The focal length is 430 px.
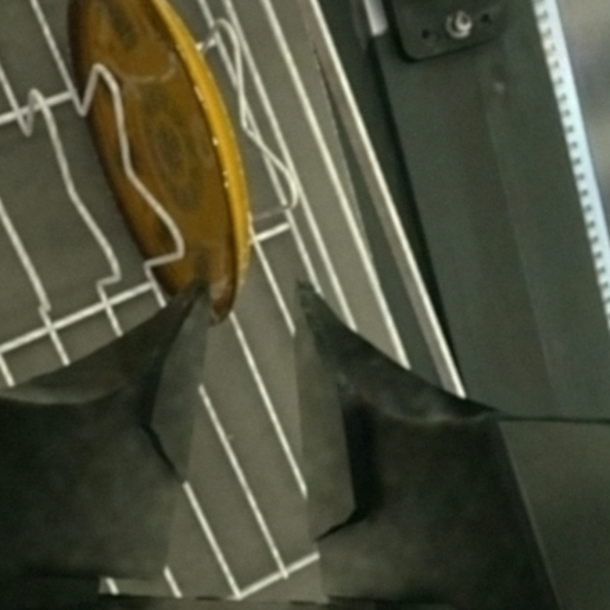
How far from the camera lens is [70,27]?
0.521 feet

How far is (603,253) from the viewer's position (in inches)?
12.97

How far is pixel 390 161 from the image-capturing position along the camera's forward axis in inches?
11.20

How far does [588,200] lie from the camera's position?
31.8 centimetres

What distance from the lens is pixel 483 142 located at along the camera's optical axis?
286mm

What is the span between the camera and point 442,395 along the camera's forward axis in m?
0.071

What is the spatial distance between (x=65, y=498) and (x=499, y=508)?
0.140 ft

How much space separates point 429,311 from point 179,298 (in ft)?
0.304

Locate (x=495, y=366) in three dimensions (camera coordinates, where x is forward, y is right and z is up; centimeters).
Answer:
(32.1, 11.8, -3.0)

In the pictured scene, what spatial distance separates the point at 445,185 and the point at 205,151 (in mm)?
187

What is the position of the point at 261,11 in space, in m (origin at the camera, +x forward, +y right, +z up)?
(0.231, -0.029, 0.181)

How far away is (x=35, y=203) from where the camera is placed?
21.9cm

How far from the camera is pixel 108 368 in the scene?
74 mm

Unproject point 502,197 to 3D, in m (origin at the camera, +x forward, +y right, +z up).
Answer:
(0.298, 0.122, 0.079)

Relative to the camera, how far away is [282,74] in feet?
0.793
